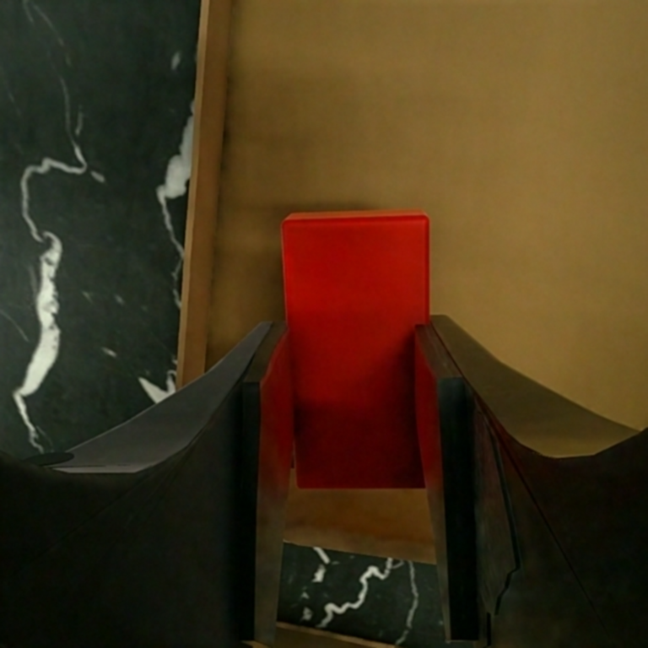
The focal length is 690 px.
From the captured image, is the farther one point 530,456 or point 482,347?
point 482,347

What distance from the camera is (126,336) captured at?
198mm

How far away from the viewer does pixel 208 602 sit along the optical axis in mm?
93

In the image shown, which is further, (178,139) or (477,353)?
(178,139)

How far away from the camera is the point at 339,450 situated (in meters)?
0.148

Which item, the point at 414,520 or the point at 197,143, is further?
the point at 414,520

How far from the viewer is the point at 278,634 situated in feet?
0.695

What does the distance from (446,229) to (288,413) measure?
0.236 ft

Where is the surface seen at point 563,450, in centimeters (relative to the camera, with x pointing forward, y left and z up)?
(6.9, -2.4, -1.3)

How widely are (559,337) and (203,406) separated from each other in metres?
0.121

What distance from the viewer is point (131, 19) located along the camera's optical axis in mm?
176

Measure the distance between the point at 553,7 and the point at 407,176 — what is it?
0.052 meters

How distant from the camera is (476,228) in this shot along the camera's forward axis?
18.2cm

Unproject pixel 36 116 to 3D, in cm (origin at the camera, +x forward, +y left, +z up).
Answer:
(18.4, 7.6, 5.5)

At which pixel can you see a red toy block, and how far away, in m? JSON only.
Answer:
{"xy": [366, 268], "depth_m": 0.137}

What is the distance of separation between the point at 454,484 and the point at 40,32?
0.154m

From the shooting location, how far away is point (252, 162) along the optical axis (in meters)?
0.181

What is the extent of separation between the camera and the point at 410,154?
178mm
